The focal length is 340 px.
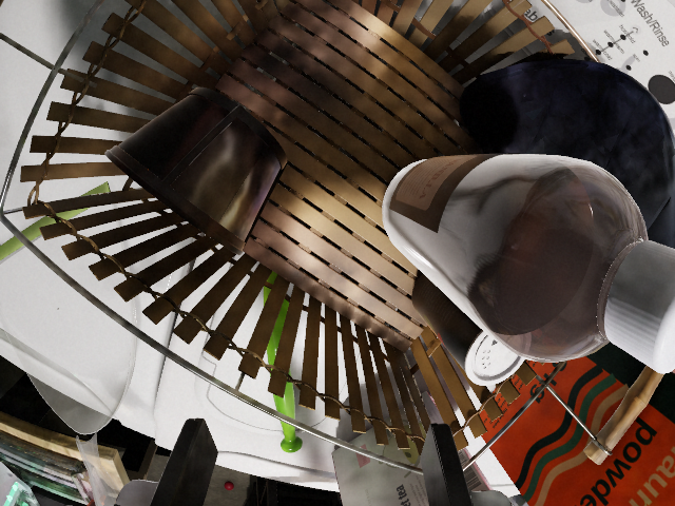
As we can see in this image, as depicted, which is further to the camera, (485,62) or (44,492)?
(44,492)

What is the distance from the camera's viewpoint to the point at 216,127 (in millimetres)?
130

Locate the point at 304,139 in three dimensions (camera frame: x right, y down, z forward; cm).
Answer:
(-2.1, -7.2, 20.4)

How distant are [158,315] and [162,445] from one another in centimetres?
33.9

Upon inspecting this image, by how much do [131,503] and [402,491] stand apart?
8.54 inches

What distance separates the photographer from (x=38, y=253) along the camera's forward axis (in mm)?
118

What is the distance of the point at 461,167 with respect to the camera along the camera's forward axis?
0.13 metres

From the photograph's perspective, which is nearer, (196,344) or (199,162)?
(199,162)

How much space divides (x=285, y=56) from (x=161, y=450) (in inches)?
54.51

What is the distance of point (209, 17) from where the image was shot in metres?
0.15

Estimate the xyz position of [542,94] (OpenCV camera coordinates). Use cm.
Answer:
(11.8, -9.1, 15.3)

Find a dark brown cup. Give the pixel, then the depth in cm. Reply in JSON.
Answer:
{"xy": [228, 181], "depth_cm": 13.7}

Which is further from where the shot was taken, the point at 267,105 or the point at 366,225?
the point at 366,225

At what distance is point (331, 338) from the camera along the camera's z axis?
212 millimetres

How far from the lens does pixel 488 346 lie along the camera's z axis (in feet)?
0.51

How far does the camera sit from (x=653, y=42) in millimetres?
122

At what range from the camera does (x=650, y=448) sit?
12.6 centimetres

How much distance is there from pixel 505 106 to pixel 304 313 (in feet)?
0.65
